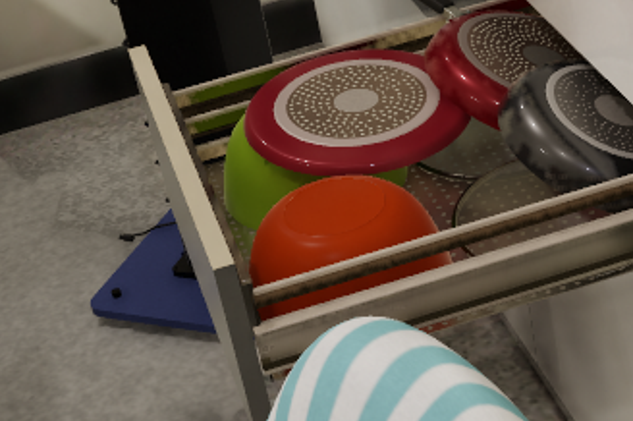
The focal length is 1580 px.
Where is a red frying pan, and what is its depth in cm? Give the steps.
Location: (336, 116)
Opposite edges: (245, 131), (445, 98)
Size in pixels = √((445 − 245)² + (131 − 98)²) = 203 px
True size ≈ 23.1 cm
Depth = focal length × true size ÷ size in pixels = 1580 × 23.1 ÷ 203 = 179.8 cm
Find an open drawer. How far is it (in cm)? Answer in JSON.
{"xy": [170, 130], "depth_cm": 172.0}
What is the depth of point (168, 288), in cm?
261.4
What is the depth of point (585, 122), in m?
1.661
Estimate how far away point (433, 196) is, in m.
1.804
